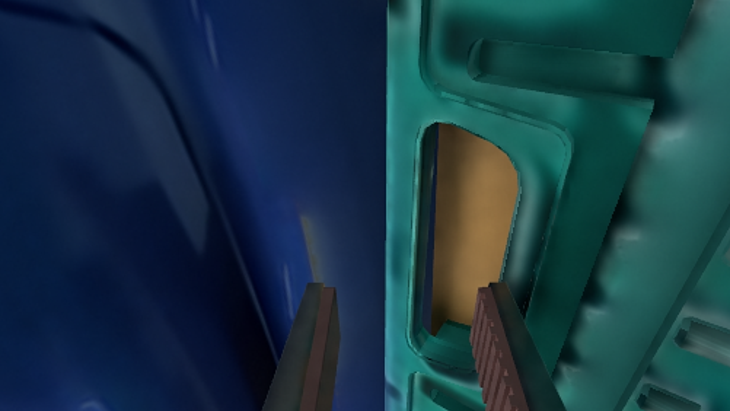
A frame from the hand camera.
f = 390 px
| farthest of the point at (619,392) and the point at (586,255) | the point at (619,392) |
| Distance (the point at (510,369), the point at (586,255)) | 1.3 inches |
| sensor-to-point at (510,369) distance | 3.0 inches |
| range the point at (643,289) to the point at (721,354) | 0.8 inches |
